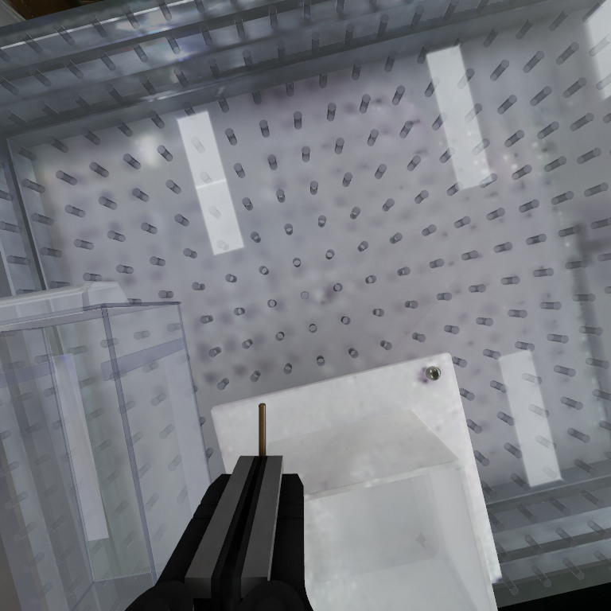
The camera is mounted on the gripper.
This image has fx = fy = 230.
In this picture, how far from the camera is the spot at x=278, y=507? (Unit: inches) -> About 2.4 inches.
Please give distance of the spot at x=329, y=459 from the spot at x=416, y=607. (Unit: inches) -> About 4.3 inches.
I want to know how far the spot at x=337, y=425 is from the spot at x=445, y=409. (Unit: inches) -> About 3.0 inches.
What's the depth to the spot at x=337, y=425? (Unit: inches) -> About 6.4 inches.
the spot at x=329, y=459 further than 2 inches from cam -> Yes.
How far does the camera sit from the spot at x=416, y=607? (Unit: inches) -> About 5.5 inches.
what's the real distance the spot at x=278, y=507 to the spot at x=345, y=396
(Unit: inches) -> About 4.2 inches.
